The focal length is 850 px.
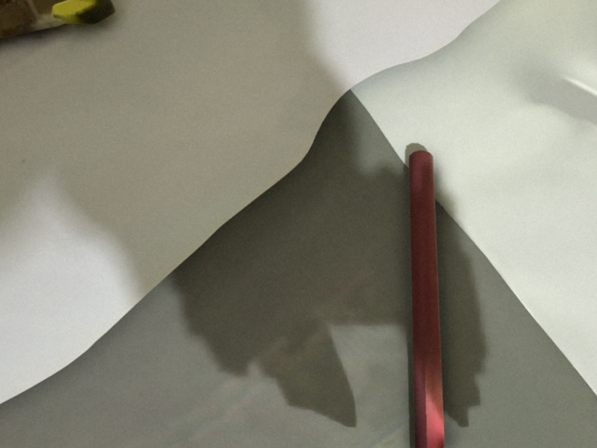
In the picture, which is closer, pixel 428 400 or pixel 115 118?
pixel 428 400

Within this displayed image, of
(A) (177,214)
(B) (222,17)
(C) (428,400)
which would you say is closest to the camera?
(C) (428,400)

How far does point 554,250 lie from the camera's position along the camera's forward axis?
0.914 ft

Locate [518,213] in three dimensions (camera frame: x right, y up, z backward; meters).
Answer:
(0.075, 0.004, -0.287)

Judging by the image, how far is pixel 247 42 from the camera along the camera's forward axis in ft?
1.052

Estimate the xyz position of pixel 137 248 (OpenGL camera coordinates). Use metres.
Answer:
(-0.051, -0.008, -0.273)

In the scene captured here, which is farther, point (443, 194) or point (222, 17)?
point (222, 17)

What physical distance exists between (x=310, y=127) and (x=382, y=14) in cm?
5.9

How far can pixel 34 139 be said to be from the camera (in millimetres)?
318

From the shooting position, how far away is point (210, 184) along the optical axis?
0.922 feet

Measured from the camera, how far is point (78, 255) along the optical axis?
0.912 ft

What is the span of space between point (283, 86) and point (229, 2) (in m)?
0.060

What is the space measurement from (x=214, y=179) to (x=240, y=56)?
60 mm

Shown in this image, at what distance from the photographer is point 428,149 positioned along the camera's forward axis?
30.5 cm

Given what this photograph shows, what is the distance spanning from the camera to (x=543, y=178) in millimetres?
293

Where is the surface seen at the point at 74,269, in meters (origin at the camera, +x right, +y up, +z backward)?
(-0.072, -0.014, -0.275)

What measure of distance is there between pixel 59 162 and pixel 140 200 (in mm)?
43

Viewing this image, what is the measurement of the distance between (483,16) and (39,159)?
179mm

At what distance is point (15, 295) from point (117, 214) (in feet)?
0.134

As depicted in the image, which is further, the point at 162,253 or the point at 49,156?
the point at 49,156

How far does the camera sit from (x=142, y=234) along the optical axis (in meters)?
0.276

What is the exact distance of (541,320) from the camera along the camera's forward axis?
0.875 ft

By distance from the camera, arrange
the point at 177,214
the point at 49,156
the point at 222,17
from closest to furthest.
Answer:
the point at 177,214 < the point at 49,156 < the point at 222,17
